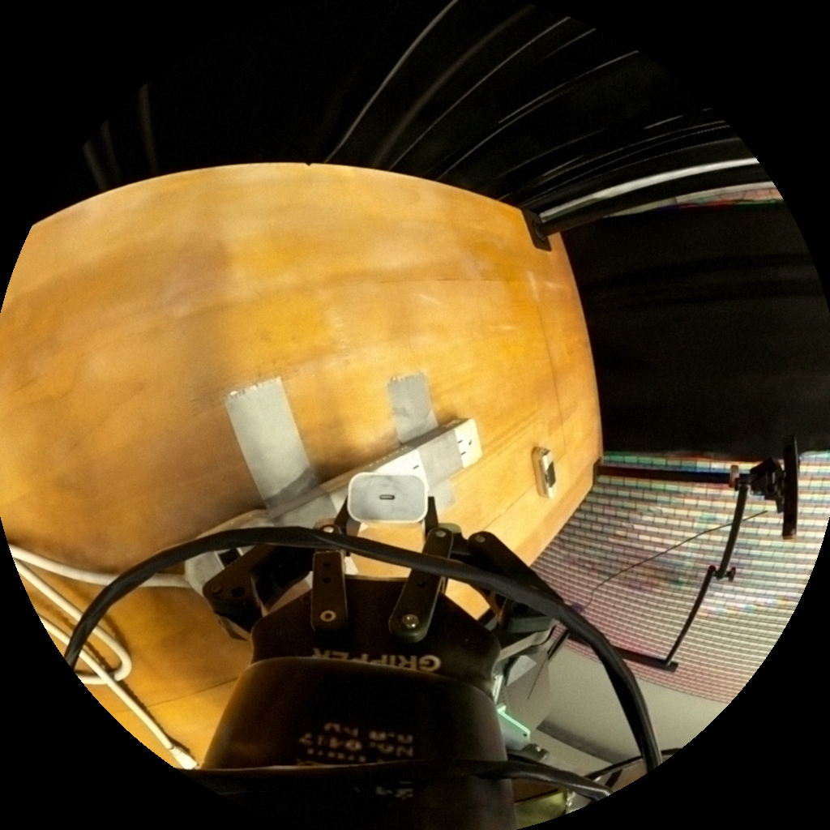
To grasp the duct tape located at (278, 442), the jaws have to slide left.
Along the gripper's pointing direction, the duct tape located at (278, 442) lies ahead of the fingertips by 0.037 meters.
